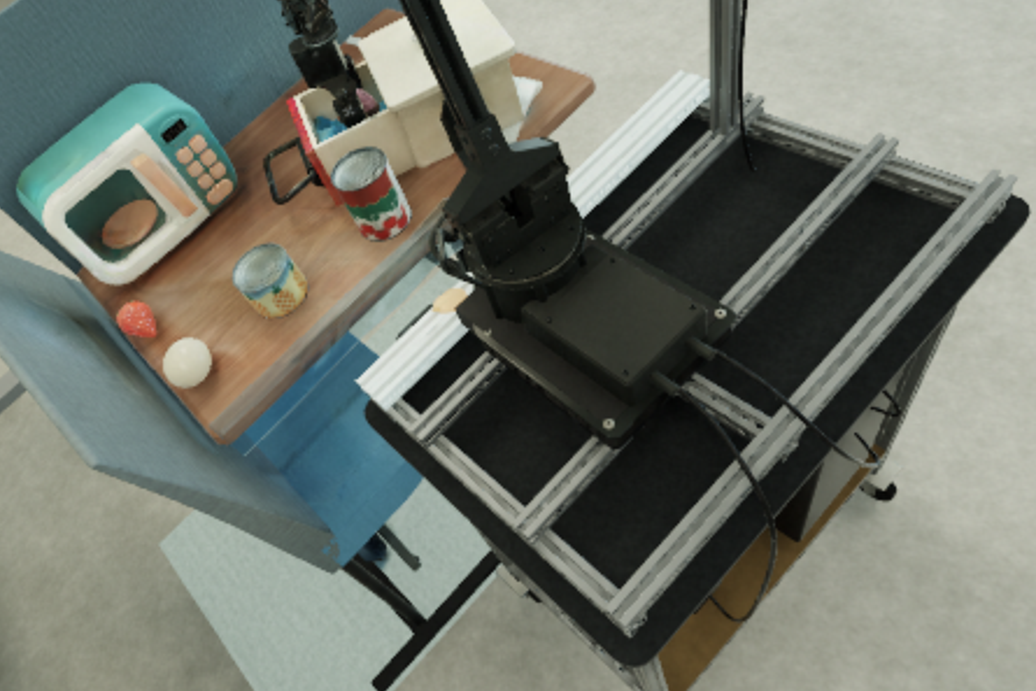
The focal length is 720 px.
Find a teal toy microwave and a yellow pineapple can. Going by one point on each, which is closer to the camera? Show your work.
Teal toy microwave: at (101, 215), depth ~ 83.1 cm
Yellow pineapple can: at (264, 273), depth ~ 75.4 cm
Compare the depths: 75.4 < 83.1
Answer: yellow pineapple can
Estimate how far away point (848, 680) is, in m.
0.985
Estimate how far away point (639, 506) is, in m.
0.580
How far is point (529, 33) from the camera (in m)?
2.013
